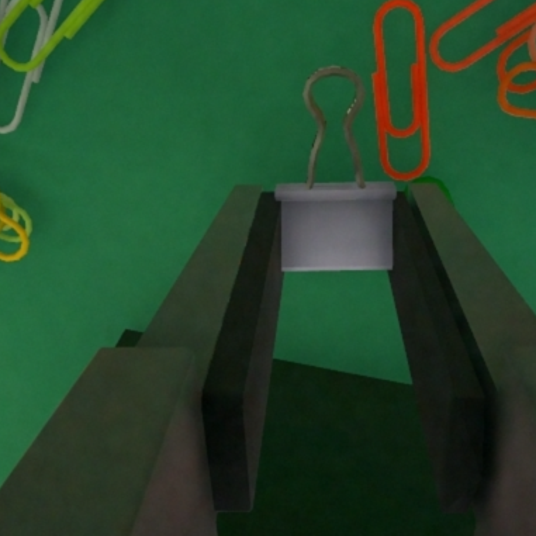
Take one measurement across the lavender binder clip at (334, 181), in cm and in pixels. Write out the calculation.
Physical span ≈ 2.7 cm
Edge pixels: (333, 65), (336, 270)
Apparent span = √((336 - 333)² + (270 - 65)²) = 205 px
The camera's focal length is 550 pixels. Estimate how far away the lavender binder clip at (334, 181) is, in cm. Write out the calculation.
Depth = focal length × physical span / apparent span = 550 × 2.7 / 205 = 7.2 cm
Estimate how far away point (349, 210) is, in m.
0.077
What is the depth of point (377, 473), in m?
0.087
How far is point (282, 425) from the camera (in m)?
0.092
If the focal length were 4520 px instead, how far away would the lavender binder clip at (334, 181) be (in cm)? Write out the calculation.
Depth = focal length × physical span / apparent span = 4520 × 2.7 / 205 = 59.5 cm
